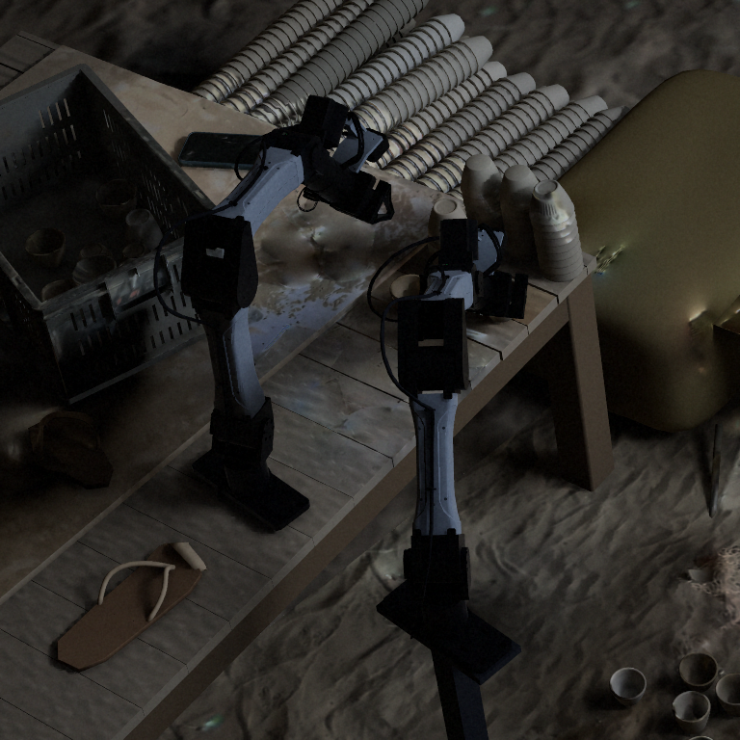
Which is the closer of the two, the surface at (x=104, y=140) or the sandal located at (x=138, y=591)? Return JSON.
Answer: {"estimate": "sandal located at (x=138, y=591)"}
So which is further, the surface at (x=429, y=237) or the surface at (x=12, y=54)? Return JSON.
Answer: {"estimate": "surface at (x=12, y=54)"}
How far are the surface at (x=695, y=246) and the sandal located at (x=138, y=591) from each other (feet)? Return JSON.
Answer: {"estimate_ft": 4.0}
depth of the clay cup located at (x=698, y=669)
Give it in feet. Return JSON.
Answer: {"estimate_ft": 15.0}
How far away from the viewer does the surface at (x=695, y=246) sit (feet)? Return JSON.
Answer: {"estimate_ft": 16.1}
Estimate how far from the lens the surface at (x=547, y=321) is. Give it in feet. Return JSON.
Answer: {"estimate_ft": 15.1}
